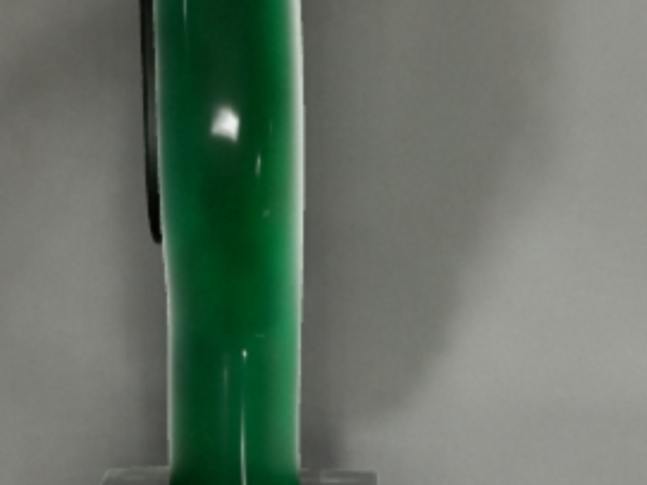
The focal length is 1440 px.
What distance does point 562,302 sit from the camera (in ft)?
0.425

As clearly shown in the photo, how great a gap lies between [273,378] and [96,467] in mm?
29

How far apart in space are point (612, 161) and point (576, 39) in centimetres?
1.1

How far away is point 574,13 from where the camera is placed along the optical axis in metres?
0.126

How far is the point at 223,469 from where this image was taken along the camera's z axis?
4.33 inches

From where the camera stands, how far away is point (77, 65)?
0.127 m

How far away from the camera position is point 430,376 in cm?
13.0

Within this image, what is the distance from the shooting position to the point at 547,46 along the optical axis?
0.127 metres

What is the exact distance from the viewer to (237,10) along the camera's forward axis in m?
0.099

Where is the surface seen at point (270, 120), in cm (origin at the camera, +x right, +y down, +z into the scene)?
(-0.4, -0.9, 10.1)

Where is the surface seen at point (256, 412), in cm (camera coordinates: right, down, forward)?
(-0.5, 1.3, 11.0)

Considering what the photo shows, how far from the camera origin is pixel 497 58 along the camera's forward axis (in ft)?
0.416

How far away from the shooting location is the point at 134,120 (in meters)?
0.128

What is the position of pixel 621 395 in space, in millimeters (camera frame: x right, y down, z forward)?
(27, 14, 130)
